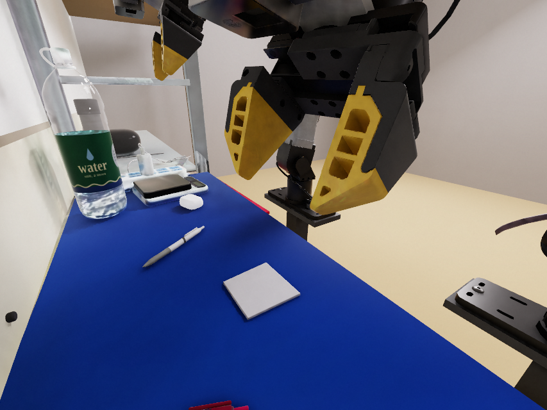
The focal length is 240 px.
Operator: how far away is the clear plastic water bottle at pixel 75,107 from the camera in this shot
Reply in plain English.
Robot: The camera is 42.0 cm from the clear plastic water bottle at pixel 75,107.
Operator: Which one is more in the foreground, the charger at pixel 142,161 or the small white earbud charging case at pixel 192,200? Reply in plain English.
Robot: The small white earbud charging case is nearer.
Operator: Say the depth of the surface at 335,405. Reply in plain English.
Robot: I'd say 21.1 cm.
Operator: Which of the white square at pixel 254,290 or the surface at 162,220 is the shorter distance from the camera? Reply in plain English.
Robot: The white square at pixel 254,290 is closer.
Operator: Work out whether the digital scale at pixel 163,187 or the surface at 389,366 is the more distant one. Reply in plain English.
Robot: The digital scale at pixel 163,187.
